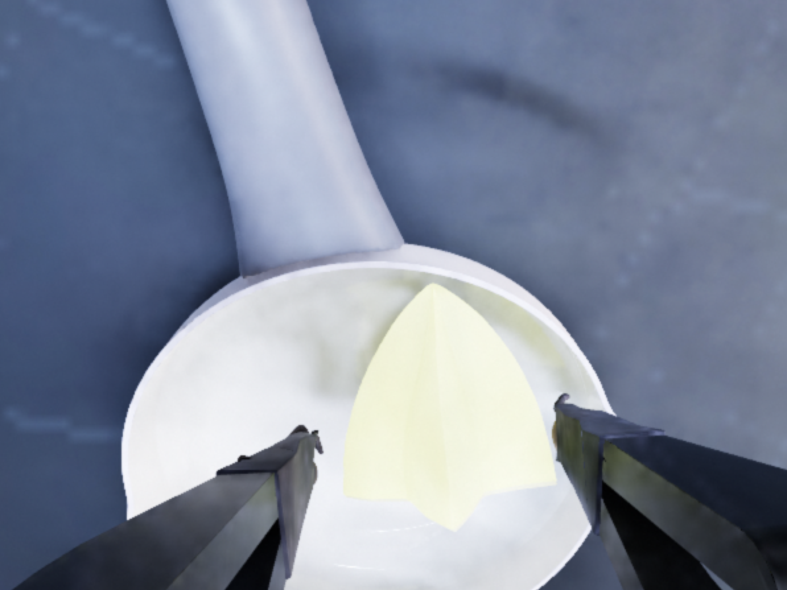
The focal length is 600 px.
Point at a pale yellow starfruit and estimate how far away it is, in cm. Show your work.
Position in the image: (417, 388)
Edge pixels: (431, 519), (492, 328)
Size in the image = sqrt((492 - 431)^2 + (519 - 328)^2) = 201 px
Real size ≈ 4.5 cm
Depth = focal length * real size / size in the image = 600 * 4.5 / 201 = 13.4 cm
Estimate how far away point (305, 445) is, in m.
0.134
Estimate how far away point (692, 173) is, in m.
0.152
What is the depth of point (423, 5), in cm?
13.1
